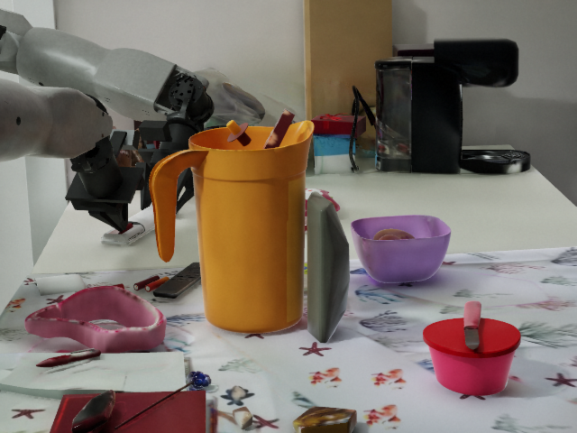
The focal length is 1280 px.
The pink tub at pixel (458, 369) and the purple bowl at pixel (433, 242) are 37 centimetres apart.
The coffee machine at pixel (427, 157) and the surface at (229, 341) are 93 centimetres apart.
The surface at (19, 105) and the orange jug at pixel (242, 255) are 32 centimetres apart.
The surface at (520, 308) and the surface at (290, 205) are 33 centimetres apart.
